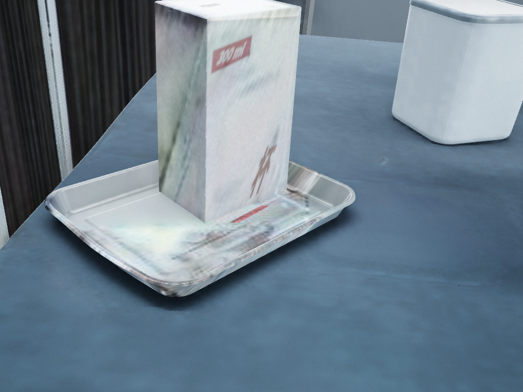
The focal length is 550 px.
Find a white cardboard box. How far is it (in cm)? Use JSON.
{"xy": [220, 66], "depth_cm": 46.1}
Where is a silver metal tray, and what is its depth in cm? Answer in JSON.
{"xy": [131, 226], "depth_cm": 51.4}
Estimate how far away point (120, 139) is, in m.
0.692
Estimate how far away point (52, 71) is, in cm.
147.7
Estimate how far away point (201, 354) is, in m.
0.381
